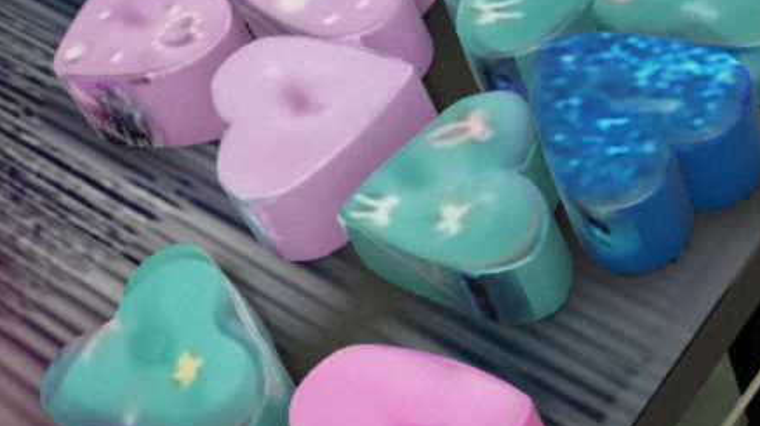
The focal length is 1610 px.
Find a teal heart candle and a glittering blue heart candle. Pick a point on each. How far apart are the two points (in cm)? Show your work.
Teal heart candle: at (454, 240), depth ≈ 28.8 cm
Glittering blue heart candle: at (680, 119), depth ≈ 28.4 cm
Offset across the image ≈ 4.5 cm
Depth offset = 28.8 - 28.4 = 0.4 cm
Total distance = √(offset across the image² + depth offset²) = √(4.5² + 0.4²) = 4.5 cm
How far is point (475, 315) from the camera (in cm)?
29.7
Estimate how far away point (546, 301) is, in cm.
29.0
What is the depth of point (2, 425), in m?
0.32
